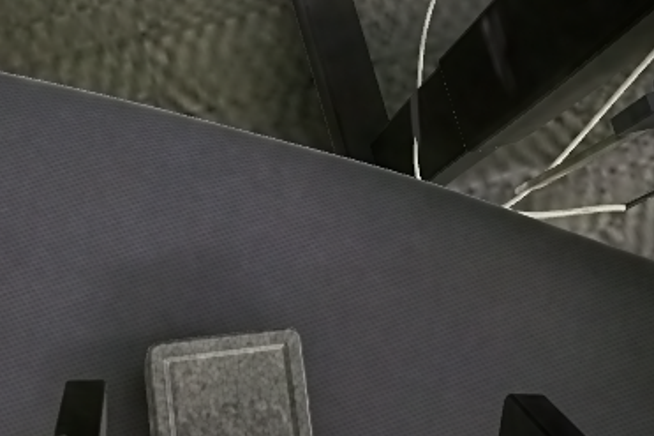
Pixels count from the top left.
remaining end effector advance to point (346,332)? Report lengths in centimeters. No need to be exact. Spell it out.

fourteen centimetres

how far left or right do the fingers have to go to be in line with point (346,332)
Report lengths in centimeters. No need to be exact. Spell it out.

right four centimetres

